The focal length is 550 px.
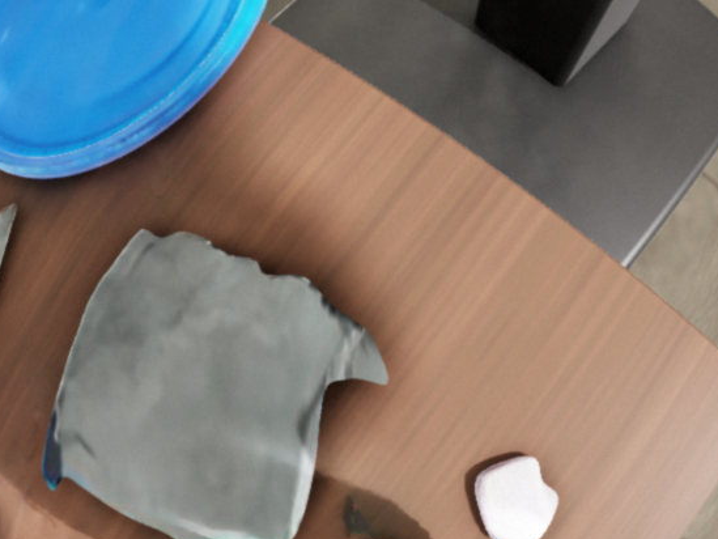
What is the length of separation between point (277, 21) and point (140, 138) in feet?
1.84

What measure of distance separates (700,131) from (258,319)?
0.69 m

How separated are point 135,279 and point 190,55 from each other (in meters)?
0.10

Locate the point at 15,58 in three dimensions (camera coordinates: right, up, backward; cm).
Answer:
(-18.1, 11.3, -23.8)

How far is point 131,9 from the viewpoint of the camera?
234 millimetres

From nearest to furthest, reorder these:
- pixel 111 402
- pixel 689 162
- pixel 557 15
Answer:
1. pixel 111 402
2. pixel 557 15
3. pixel 689 162

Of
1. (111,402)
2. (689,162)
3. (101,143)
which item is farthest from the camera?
(689,162)

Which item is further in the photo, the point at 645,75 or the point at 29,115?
the point at 645,75

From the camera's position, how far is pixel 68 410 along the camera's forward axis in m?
0.18

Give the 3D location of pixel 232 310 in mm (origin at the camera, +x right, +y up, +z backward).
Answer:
(-45, -14, -192)

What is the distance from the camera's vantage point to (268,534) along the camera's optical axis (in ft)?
0.63

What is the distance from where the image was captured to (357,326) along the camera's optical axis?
17.1 centimetres

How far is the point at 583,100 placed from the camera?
2.121 feet

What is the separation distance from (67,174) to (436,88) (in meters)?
0.53

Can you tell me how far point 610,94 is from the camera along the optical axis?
64.5cm

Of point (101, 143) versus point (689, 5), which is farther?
point (689, 5)

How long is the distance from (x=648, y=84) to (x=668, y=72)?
0.04 m

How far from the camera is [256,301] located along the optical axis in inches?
7.48

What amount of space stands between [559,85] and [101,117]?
586 mm

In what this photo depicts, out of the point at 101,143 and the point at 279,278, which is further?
the point at 101,143

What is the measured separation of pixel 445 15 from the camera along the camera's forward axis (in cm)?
68.1

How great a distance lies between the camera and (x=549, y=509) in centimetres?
18.3

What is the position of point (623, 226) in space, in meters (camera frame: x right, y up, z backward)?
(0.320, 0.056, -0.618)
